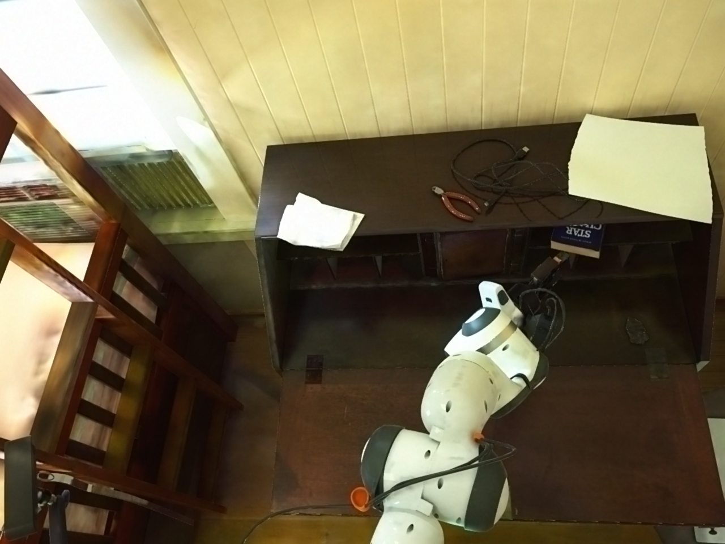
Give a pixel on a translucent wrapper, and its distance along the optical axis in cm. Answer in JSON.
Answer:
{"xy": [635, 333], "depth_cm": 137.5}

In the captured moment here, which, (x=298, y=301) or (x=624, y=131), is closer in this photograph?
(x=624, y=131)

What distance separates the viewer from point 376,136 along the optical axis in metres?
1.477

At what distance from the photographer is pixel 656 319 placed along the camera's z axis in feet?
4.548

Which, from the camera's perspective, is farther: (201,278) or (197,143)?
(201,278)

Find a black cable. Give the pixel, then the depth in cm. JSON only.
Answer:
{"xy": [491, 202], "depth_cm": 128.7}

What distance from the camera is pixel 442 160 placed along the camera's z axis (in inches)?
54.33

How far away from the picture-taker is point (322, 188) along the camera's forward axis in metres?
1.398

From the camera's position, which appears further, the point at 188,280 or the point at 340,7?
the point at 188,280

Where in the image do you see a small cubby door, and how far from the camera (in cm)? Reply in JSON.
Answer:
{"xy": [482, 251], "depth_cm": 139.7}

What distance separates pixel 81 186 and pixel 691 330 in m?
1.505

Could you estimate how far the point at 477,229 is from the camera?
4.226 feet

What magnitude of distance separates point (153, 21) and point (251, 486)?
1.616 m

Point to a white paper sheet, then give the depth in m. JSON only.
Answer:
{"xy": [641, 160], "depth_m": 1.291}

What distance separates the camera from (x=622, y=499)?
123.8cm

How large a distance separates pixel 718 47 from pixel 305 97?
871 mm

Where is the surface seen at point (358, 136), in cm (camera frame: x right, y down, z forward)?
(-0.9, -33.9, 148.0)

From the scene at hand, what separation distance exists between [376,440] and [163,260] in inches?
48.51

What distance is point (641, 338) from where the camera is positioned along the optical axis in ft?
4.484

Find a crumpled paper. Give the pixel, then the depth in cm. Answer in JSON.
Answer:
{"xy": [311, 232], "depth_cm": 134.4}

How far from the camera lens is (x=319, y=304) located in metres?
1.545

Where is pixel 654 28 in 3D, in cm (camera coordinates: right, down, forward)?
(57.3, -47.9, 116.1)
